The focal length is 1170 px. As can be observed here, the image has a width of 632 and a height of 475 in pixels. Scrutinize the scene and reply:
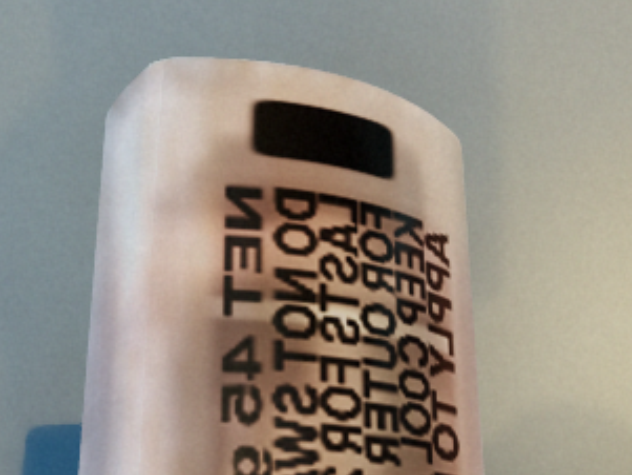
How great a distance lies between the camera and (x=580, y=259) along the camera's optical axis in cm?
28.4

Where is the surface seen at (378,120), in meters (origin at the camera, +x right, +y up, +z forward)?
(0.007, 0.013, 0.136)

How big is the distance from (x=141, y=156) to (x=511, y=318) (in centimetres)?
16.9

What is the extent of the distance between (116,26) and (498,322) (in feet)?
0.405

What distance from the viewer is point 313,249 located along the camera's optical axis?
4.95 inches

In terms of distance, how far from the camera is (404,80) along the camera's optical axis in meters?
0.297

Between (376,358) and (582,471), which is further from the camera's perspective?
(582,471)

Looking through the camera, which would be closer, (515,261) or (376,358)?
(376,358)

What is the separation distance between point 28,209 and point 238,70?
0.571ft

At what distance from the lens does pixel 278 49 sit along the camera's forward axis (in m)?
0.301

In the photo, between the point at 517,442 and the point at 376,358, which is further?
the point at 517,442

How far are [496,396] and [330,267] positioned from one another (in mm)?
160

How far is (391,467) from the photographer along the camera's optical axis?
0.400 feet

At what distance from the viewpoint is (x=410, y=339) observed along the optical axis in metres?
0.129

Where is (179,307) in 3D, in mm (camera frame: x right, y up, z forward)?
(-14, -7, 120)

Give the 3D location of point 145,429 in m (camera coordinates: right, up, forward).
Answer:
(-0.017, -0.019, 0.116)

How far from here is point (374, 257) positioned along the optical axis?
0.129 m

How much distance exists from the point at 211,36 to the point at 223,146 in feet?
0.592

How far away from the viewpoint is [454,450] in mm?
130

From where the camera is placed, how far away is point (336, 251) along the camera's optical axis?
0.127 meters
